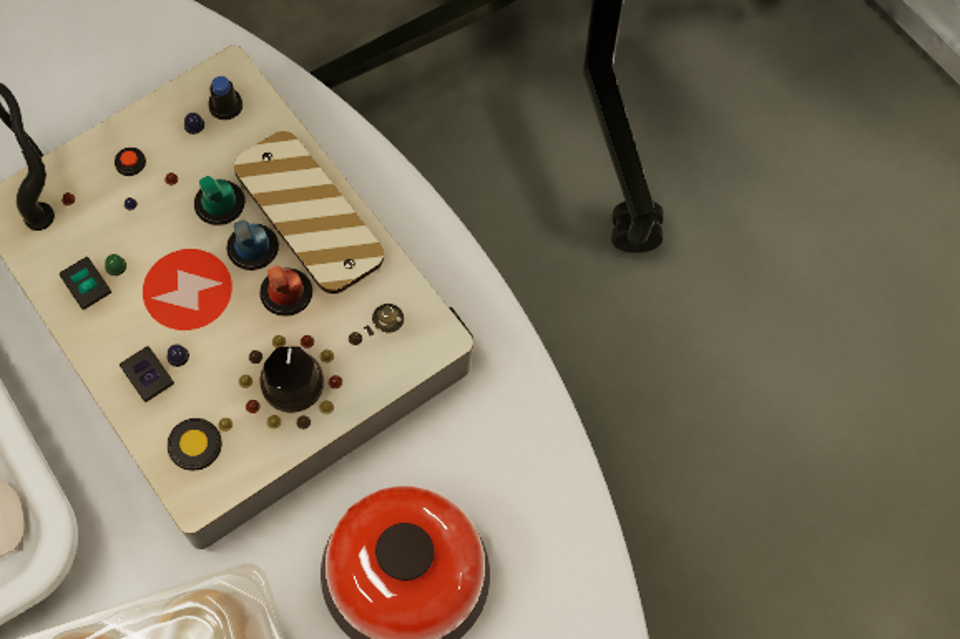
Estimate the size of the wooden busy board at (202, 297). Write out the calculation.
Actual span ≈ 14.8 cm
Endpoints: (81, 378), (358, 194)
Apparent span = √((358 − 81)² + (378 − 194)²) = 333 px
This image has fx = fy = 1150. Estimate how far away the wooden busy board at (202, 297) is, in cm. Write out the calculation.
Depth = focal length × actual span ÷ apparent span = 1150 × 14.8 ÷ 333 = 51.1 cm
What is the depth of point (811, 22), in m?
1.43
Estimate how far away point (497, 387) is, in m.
0.52
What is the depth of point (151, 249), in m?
0.52
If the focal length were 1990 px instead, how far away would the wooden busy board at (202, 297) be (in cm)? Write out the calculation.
Depth = focal length × actual span ÷ apparent span = 1990 × 14.8 ÷ 333 = 88.4 cm
